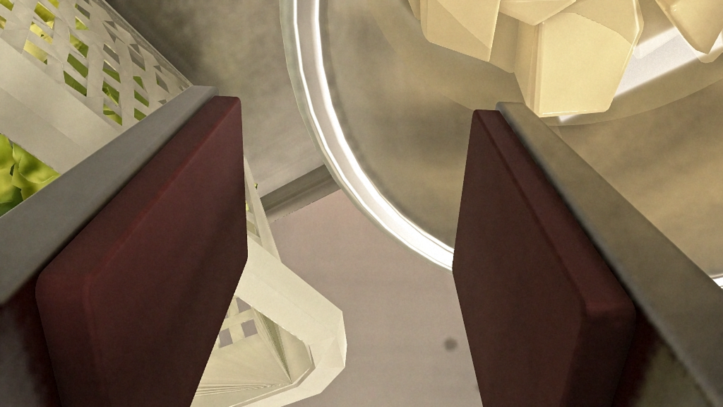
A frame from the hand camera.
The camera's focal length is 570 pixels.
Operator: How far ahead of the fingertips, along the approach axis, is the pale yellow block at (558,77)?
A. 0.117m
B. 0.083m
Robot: A
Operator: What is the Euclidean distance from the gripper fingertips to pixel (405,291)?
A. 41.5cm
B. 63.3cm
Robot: A
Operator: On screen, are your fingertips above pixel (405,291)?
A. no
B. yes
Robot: B
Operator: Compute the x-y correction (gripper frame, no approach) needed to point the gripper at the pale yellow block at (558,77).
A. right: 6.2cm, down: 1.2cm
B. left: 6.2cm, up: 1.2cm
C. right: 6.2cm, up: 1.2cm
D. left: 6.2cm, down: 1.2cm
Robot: A
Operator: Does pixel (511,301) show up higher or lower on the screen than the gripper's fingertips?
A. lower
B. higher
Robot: A
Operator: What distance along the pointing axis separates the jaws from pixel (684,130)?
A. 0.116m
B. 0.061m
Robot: A
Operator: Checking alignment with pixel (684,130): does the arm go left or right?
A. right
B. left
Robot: A
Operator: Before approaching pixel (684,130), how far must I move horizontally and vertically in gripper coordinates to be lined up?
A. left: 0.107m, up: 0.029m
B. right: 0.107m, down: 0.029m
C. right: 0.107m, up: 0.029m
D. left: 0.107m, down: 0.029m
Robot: B
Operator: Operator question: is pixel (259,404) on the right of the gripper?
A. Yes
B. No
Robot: B
